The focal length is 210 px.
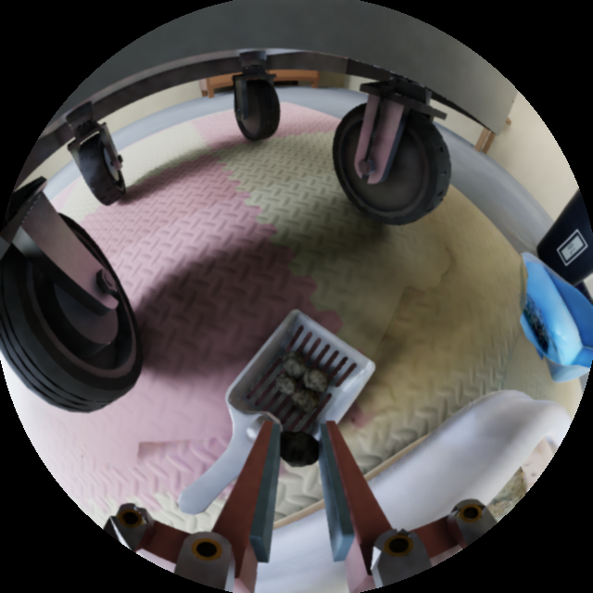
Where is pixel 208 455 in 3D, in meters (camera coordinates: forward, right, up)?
(0.136, -0.078, -0.141)

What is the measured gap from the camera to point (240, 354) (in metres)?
0.184

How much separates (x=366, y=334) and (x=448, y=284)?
153mm

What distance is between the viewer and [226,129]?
1.638ft

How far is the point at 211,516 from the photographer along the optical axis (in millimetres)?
103

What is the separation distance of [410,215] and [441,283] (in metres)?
0.102

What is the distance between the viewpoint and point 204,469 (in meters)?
0.129

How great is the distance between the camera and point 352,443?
14.8 centimetres

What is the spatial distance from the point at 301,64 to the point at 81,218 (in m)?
0.643

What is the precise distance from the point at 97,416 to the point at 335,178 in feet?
1.661

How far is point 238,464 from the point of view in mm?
114

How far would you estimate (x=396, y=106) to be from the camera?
12.2 centimetres

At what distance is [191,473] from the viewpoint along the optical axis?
0.125 m

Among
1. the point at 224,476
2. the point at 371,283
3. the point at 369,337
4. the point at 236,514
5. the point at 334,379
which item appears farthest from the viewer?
the point at 371,283

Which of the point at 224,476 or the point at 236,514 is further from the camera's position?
the point at 224,476

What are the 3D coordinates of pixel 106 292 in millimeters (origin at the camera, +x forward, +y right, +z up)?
(111, -144, 3)

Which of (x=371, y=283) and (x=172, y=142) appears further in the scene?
(x=172, y=142)
